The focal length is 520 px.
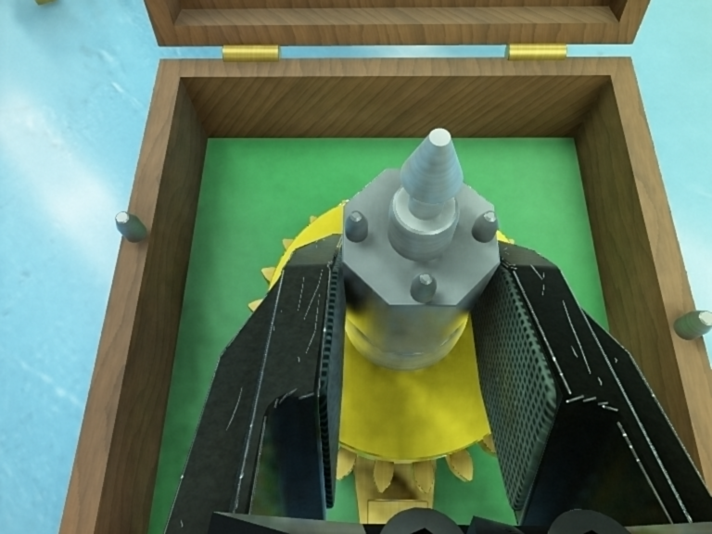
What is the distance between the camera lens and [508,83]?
0.539 feet

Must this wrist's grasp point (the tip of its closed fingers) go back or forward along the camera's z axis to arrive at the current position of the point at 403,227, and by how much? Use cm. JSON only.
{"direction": "back", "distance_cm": 3.8}

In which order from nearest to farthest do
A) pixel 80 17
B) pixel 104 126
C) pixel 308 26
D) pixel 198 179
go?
pixel 308 26 < pixel 198 179 < pixel 104 126 < pixel 80 17

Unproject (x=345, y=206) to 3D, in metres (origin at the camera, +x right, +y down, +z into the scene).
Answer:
(-0.002, -0.010, 0.083)

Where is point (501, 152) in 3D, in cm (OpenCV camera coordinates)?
(5.2, -4.1, 18.7)

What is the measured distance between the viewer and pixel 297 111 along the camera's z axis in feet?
0.583

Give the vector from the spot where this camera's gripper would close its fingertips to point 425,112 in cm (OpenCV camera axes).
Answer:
(1.3, -4.8, 6.8)

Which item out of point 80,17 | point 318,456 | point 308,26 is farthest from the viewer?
point 80,17

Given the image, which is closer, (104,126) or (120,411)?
(120,411)

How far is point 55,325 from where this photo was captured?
178mm

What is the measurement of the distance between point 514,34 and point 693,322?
0.322 ft

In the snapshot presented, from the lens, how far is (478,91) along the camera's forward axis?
16.7 cm

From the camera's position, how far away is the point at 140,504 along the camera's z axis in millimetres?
136

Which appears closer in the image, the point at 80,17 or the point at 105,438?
the point at 105,438

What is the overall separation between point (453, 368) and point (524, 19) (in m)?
0.113

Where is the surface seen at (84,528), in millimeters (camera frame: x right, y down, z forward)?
(-59, 57, 113)

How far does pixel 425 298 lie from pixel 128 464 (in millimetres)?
97

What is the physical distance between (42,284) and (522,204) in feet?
0.562

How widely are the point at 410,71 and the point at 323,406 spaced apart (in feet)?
0.423

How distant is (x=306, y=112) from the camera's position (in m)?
0.178

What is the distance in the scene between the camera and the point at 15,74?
0.224 metres

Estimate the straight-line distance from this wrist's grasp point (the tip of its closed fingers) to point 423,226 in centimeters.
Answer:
3.8

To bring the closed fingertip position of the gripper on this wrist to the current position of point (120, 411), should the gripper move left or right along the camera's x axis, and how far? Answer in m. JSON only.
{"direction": "left", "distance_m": 0.067}

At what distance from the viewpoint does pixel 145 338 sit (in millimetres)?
138

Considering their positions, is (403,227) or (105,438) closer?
(403,227)

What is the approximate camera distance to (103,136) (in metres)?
0.210

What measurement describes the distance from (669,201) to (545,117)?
6.0cm
